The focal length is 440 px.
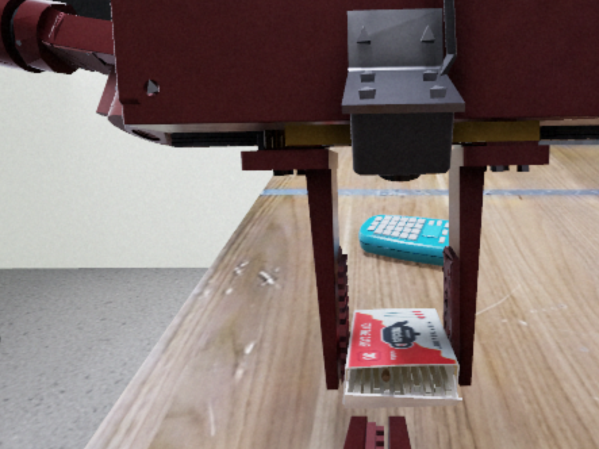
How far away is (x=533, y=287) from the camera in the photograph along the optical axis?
1.021 ft

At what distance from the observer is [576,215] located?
0.414m

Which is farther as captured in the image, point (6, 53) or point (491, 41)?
point (6, 53)

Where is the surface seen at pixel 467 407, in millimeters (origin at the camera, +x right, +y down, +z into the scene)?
(90, 98, 223)

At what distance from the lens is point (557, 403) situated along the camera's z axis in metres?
0.216

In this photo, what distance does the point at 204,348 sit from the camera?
0.969 ft

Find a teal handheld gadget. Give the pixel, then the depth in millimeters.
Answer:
(419, 231), 372 millimeters

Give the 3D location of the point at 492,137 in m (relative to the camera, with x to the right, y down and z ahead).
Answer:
(0.059, -0.027, 0.124)

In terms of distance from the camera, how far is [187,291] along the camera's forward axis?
200.6 centimetres

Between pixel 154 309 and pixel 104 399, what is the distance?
0.463m

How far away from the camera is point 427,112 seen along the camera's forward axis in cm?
9.3

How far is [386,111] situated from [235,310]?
0.258 m

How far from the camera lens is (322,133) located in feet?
0.437

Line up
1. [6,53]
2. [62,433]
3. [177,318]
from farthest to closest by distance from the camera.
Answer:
[62,433]
[6,53]
[177,318]

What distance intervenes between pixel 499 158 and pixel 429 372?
7.6 cm

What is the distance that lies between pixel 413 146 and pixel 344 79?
0.039 m

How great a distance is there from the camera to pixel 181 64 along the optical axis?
13.4 centimetres
